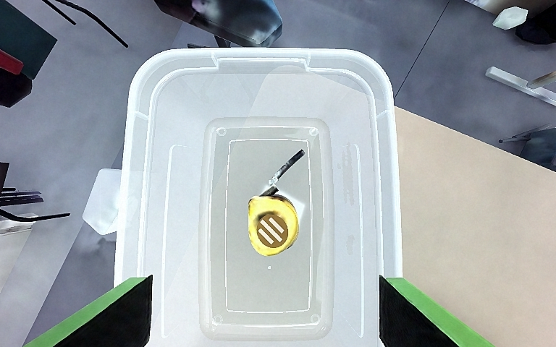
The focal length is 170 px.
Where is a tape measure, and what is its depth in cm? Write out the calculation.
Pixel: (266, 240)
Endpoints: (249, 199), (292, 203)
Size in the image = sqrt((292 - 249)**2 + (203 - 199)**2) = 43 px
Real size ~ 5.1 cm
Depth = focal length * real size / size in the image = 170 * 5.1 / 43 = 20.2 cm
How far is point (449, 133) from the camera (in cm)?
24.6
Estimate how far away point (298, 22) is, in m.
1.189
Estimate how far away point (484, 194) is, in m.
0.242
